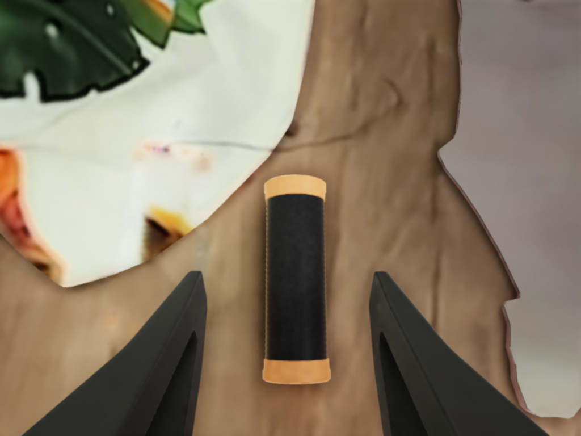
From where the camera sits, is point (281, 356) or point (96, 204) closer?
point (281, 356)

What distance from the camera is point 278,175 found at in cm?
14.8

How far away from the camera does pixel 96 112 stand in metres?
0.131

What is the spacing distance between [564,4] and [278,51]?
0.332ft

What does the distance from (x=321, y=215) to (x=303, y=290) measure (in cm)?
2.3

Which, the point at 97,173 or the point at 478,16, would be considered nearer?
the point at 97,173

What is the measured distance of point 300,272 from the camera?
0.122 m

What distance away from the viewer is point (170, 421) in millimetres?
101

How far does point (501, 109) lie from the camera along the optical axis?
0.494 ft

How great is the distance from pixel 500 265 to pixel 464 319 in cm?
2.1

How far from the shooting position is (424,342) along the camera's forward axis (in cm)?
8.5

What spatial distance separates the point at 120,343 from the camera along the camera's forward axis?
0.446 ft

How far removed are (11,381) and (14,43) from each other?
9.6cm

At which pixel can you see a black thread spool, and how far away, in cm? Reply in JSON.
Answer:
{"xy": [295, 317], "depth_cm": 11.9}

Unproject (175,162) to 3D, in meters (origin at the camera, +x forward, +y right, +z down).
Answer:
(0.147, -0.038, -0.018)

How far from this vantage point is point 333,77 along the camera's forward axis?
157mm

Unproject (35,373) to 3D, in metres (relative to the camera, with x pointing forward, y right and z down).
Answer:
(0.134, -0.077, 0.047)
